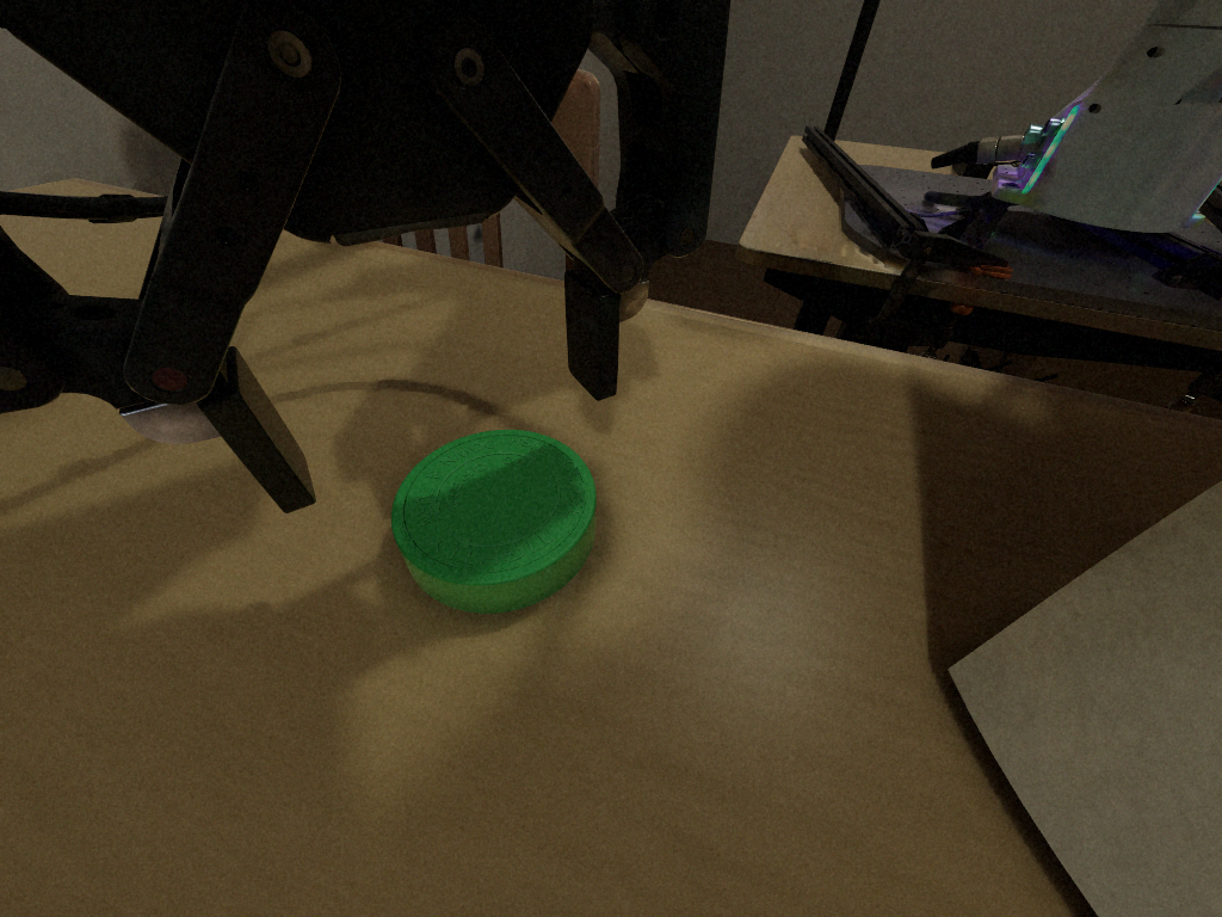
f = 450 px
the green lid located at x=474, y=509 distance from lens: 15.2 cm
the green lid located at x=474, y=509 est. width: 6.7 cm
